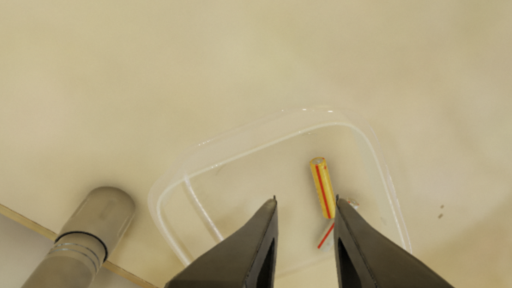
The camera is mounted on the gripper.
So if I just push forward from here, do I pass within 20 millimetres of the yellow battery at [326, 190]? no
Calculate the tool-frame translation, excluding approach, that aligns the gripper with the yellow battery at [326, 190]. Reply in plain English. You'd move 15 millimetres to the right and 31 millimetres down.
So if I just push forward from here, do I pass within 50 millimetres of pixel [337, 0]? no
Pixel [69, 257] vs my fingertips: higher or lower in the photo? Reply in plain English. Pixel [69, 257] is lower in the photo.
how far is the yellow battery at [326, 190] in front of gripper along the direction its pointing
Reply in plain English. Approximately 58 millimetres.
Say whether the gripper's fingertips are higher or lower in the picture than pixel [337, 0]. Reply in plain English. The gripper's fingertips are lower in the picture.
